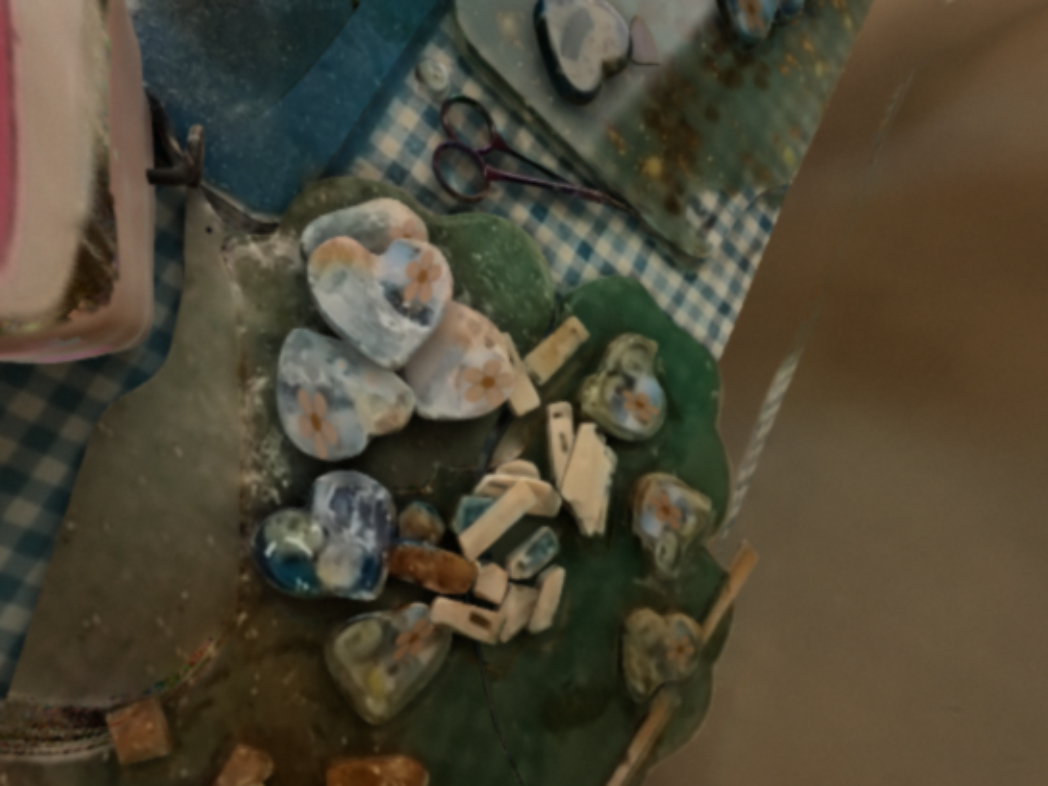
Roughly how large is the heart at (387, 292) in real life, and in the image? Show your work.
True size ≈ 4.8 cm
Endpoints: (330, 240), (432, 332)
Apparent size = √((432 - 330)² + (332 - 240)²) = 137 px
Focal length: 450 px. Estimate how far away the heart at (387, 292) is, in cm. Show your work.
Depth = focal length · true size / apparent size = 450 · 4.8 / 137 = 15.8 cm
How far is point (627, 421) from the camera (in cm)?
22.0
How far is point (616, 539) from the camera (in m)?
0.226
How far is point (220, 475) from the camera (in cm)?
16.2
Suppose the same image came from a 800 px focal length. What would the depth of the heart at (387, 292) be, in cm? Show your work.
Depth = focal length · true size / apparent size = 800 · 4.8 / 137 = 28.0 cm
